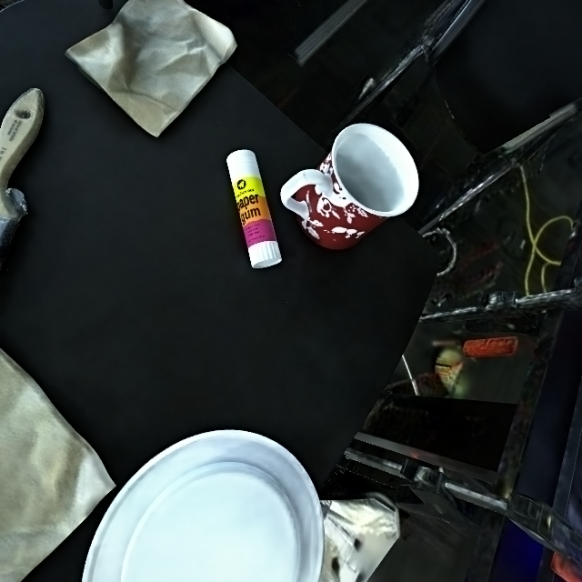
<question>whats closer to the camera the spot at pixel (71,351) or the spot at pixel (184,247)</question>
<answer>spot at pixel (71,351)</answer>
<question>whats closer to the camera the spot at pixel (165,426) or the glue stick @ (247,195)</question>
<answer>spot at pixel (165,426)</answer>
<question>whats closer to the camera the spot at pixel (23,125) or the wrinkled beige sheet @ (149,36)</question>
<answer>spot at pixel (23,125)</answer>
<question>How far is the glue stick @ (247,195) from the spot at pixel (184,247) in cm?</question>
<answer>8.0</answer>
